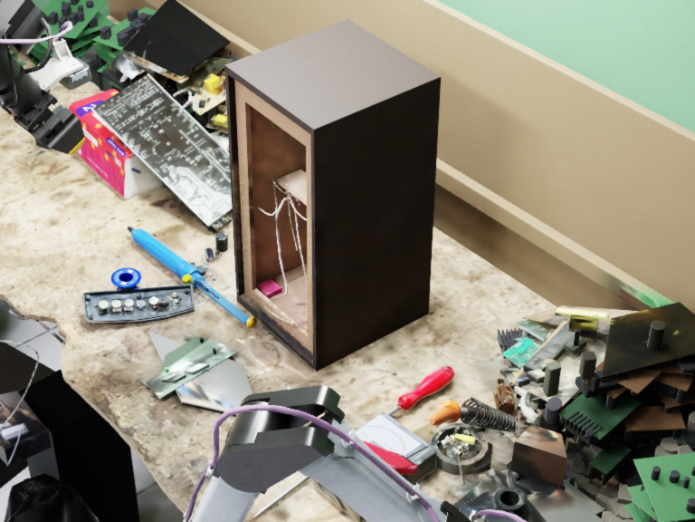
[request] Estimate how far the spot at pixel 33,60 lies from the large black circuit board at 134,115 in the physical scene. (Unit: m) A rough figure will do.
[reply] Close to 0.5 m.
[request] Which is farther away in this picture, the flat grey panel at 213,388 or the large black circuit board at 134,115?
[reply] It's the large black circuit board.
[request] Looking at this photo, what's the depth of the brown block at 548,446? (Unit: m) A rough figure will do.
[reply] About 1.9 m.
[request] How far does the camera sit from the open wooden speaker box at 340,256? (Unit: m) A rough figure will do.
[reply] Close to 2.0 m.
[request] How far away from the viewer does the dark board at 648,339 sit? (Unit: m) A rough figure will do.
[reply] Depth: 2.0 m.
